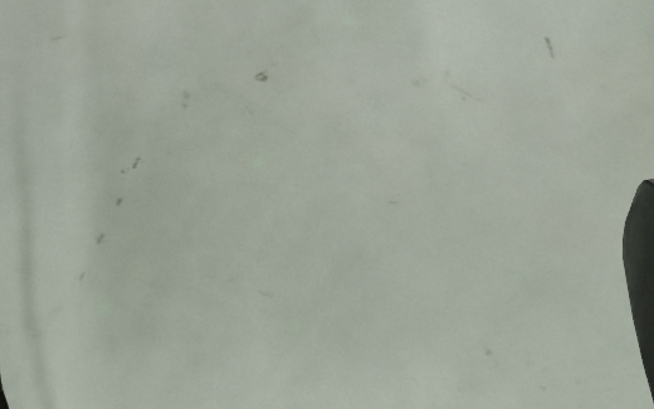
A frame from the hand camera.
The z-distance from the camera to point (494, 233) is 0.416 meters.
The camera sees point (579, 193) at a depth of 0.427 meters.
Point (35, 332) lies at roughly 0.382 meters from the camera.
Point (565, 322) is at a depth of 0.399 meters.
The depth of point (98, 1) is 0.457 meters.
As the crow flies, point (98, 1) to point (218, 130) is 0.072 meters.
